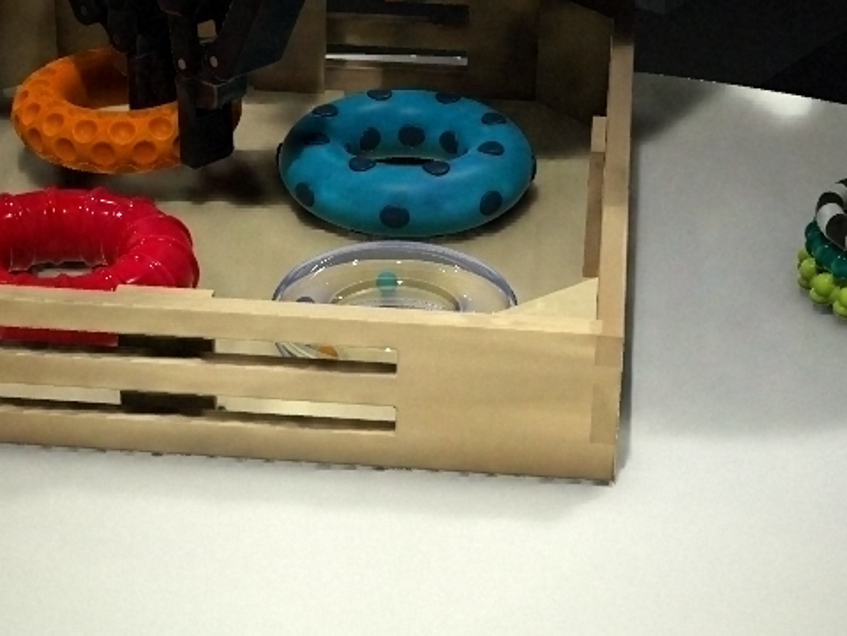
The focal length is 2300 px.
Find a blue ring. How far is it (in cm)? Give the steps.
Location: (334, 143)
Edges: (275, 157), (536, 169)
Size in the image = sqrt((536 - 275)**2 + (169 - 157)**2) = 261 px
Real size ~ 9.9 cm
Depth = focal length * real size / size in the image = 2300 * 9.9 / 261 = 87.2 cm
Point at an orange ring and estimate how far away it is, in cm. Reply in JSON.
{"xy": [136, 143], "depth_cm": 85.3}
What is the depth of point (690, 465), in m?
0.727
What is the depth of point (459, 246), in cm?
85.0
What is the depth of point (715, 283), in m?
0.836
